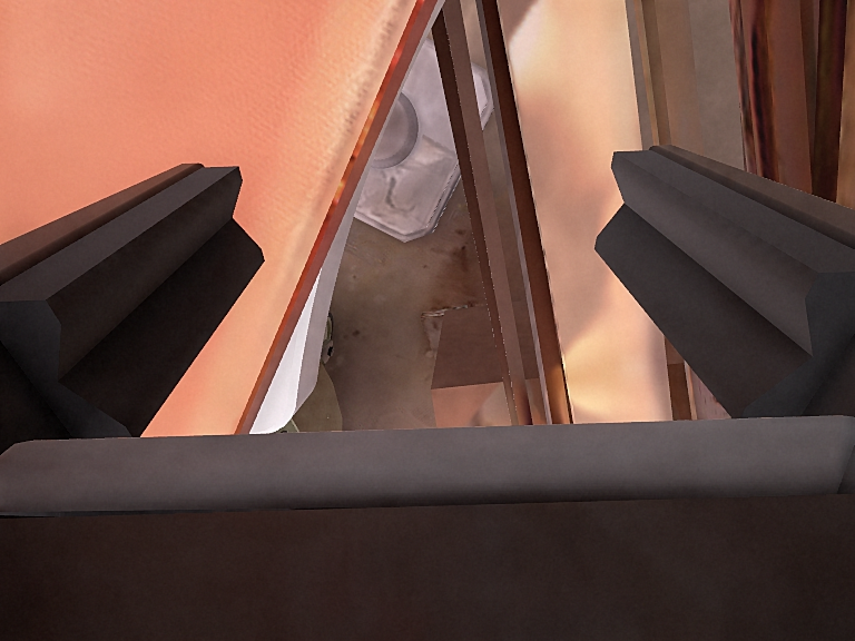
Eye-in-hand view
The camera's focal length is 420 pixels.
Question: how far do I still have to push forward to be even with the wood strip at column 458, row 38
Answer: 22.7 cm

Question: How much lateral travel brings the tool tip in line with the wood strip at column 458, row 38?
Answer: right 2.2 cm

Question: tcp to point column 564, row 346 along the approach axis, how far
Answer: 13.4 cm

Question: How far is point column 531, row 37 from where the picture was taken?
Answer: 24.9 cm

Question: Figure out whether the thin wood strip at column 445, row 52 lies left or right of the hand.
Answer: right

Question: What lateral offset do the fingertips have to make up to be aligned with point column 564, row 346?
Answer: right 10.0 cm

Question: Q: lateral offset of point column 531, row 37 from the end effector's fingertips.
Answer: right 6.4 cm

